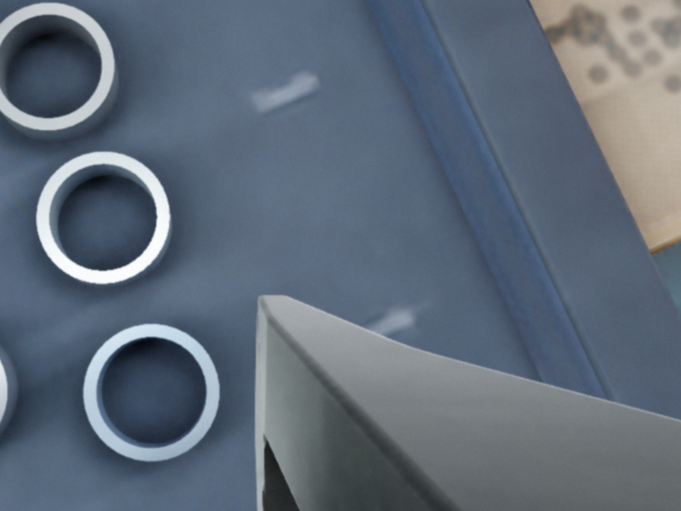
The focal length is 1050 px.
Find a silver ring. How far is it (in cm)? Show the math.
Location: (7, 37)
Endpoints: (20, 9), (83, 136)
Apparent size = sqrt((83 - 20)**2 + (136 - 9)**2) = 142 px
Real size ~ 2.5 cm
Distance from the camera = focal length * real size / apparent size = 1050 * 2.5 / 142 = 18.5 cm
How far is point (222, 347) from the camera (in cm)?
19.4
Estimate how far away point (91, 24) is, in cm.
19.0
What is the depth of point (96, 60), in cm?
20.0
